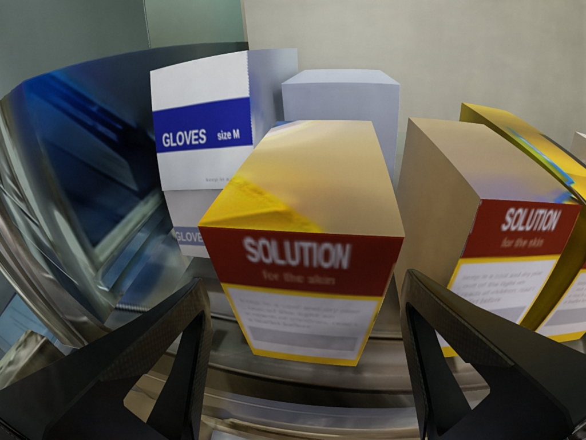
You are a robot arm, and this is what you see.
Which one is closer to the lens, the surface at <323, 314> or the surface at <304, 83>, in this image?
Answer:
The surface at <323, 314>.
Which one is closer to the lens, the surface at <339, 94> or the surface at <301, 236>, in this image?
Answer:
The surface at <301, 236>.
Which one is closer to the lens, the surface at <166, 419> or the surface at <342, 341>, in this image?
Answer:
The surface at <166, 419>.
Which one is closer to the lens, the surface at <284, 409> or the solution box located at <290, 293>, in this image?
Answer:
The solution box located at <290, 293>.
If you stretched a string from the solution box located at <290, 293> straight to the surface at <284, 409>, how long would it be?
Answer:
Approx. 8.0 centimetres.
